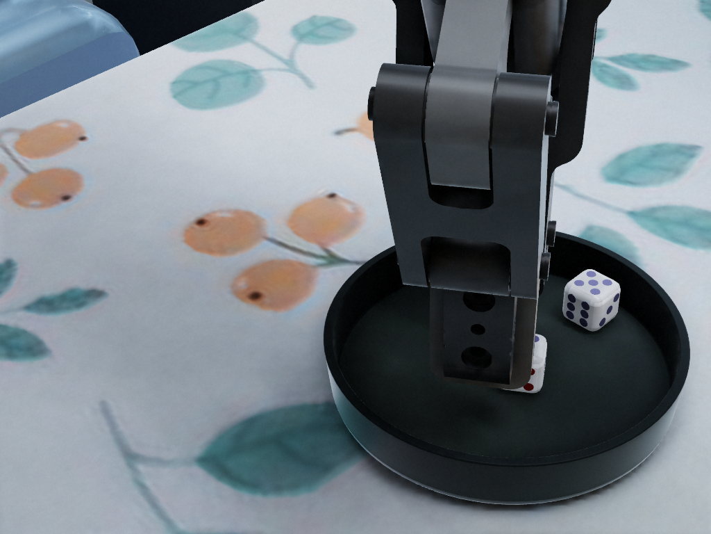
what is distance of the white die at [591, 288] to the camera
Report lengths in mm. 290 millimetres
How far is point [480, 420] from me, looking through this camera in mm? 272 millimetres
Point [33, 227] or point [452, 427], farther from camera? point [33, 227]
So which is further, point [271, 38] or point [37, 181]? point [271, 38]
